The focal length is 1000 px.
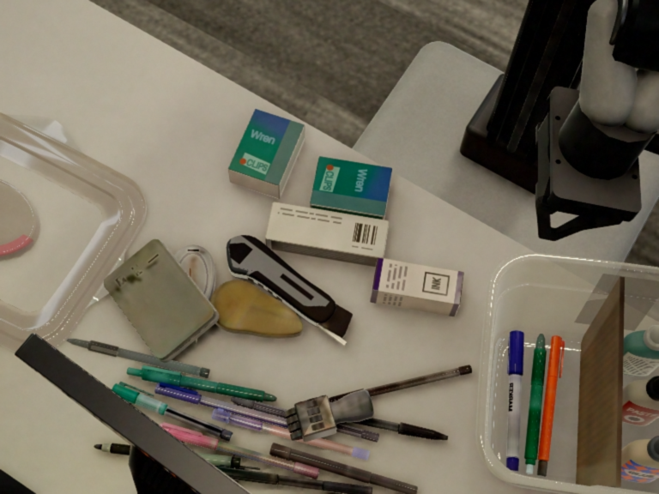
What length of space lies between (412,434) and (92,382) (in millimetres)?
453

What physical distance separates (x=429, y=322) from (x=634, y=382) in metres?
0.196

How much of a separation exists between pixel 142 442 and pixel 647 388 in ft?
1.653

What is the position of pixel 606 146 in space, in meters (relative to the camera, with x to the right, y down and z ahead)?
(0.188, -0.069, 0.679)

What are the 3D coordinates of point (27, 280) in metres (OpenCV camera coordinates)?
(-0.290, 0.032, 0.957)

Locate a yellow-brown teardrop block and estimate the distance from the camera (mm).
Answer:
[275,318], 933 mm

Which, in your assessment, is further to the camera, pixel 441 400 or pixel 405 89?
pixel 405 89

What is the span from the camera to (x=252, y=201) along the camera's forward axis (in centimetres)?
99.6

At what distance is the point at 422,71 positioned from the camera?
169.4 cm

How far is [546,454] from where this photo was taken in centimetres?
89.2

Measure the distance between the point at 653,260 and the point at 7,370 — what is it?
1.234 meters

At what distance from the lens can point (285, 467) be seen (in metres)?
0.886

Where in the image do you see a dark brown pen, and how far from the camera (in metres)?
[368,477], 0.881 metres

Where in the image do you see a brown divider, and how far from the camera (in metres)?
(611, 319), 0.849 metres

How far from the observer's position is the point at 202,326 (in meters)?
0.907

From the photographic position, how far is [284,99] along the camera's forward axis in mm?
1900

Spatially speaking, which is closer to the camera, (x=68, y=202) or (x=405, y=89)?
(x=68, y=202)

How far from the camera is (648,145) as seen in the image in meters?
0.705

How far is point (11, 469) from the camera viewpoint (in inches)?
34.91

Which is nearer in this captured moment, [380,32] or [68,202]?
[68,202]
